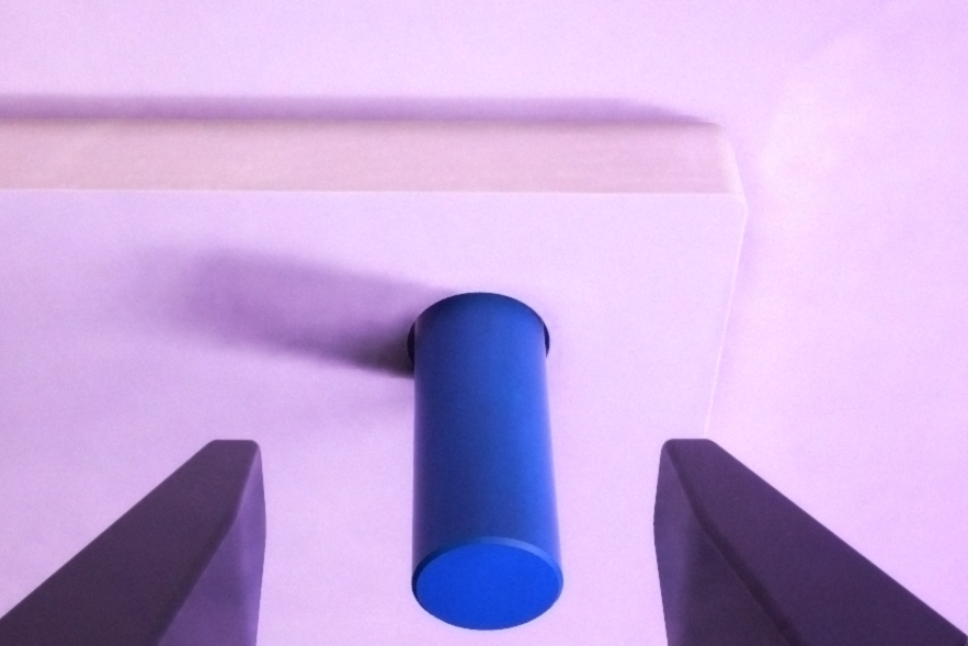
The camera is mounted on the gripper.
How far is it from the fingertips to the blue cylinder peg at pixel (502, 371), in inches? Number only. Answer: 1.8
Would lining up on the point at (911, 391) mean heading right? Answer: Yes.
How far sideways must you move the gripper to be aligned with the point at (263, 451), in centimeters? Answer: left: 2.4
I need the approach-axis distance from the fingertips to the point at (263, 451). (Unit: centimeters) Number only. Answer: 5.5
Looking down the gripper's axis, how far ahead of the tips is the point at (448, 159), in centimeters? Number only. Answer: 5.6
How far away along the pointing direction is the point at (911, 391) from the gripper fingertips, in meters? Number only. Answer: 0.069
